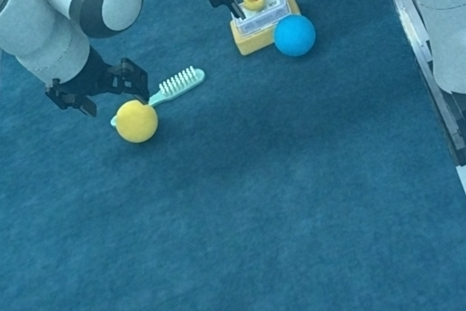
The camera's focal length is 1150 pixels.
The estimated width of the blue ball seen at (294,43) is 6 centimeters.
